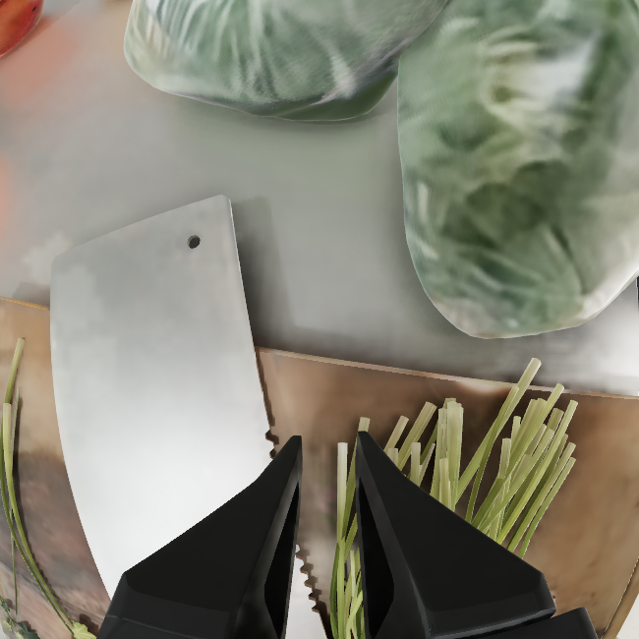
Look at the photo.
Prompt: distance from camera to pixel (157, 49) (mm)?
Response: 119 mm

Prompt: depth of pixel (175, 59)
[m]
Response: 0.120 m

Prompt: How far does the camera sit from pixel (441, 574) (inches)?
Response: 1.5 in

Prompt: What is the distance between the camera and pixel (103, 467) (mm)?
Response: 118 mm

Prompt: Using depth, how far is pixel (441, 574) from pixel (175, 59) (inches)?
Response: 7.6 in

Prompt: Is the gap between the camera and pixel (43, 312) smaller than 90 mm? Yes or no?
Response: No

